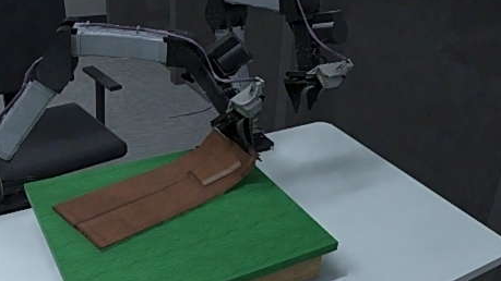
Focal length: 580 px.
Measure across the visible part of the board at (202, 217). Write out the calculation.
Actual size ≈ 48.2 cm
Endpoints: (60, 272), (281, 188)
Size in the image = √((281 - 60)² + (272 - 188)²) = 236 px
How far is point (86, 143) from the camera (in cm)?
208.4
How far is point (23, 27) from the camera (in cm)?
214.6
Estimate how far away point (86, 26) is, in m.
1.12
